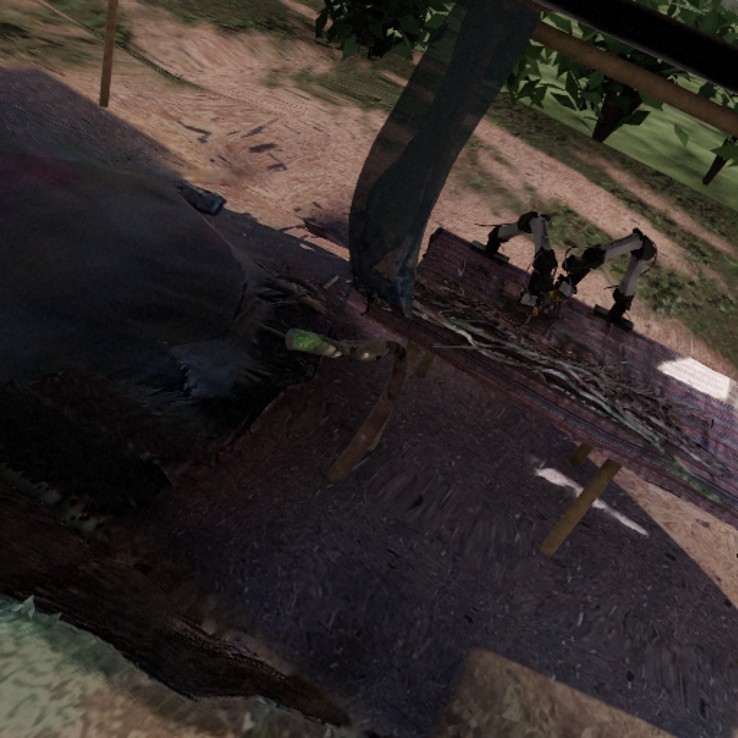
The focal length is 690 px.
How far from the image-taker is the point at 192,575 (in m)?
2.54

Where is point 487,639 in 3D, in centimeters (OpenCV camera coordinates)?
(46.8, 106.3, 269.9)

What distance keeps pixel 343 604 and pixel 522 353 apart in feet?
3.89

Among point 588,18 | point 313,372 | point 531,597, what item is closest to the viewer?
point 588,18

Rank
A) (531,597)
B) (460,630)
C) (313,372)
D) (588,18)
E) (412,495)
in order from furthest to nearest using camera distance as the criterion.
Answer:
(313,372)
(412,495)
(531,597)
(460,630)
(588,18)

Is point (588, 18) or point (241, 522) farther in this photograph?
point (241, 522)

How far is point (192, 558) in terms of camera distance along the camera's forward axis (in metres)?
2.60

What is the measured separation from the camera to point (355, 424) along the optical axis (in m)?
3.35

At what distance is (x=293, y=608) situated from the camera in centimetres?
255.6

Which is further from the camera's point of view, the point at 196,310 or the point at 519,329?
the point at 196,310

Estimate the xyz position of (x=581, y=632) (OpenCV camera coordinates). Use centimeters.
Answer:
(88.2, 109.1, 284.7)

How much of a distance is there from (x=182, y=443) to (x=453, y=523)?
1.25m

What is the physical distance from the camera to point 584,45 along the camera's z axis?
2139mm

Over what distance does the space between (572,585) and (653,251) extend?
1.50 m

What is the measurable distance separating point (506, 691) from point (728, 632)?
1.21 meters

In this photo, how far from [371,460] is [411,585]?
2.106 feet

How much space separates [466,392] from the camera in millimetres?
3773

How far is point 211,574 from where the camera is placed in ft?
8.43

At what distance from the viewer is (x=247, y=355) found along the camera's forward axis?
11.422 feet

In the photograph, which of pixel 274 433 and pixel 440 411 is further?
pixel 440 411

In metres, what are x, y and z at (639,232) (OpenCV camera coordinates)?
(1.169, -0.589, 2.969)

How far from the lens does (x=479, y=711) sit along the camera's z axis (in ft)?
8.12

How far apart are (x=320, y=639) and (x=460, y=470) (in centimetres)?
113.9
